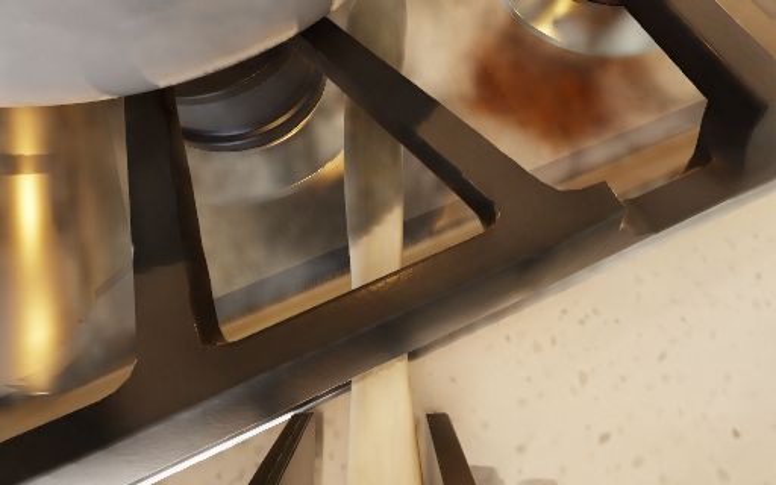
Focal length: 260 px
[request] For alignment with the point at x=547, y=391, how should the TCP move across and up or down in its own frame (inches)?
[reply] Right 2.2 inches, up 0.4 inches
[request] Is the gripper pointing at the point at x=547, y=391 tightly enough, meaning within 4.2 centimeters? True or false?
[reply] False
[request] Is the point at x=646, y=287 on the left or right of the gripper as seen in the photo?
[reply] Right
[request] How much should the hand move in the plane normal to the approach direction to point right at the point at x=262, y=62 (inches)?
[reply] Left 1.7 inches, up 5.1 inches
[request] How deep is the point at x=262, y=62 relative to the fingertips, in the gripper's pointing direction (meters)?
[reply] 0.021 meters
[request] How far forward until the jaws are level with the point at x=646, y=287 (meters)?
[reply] 0.014 meters
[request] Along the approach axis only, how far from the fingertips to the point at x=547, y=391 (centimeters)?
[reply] 0.8 centimeters
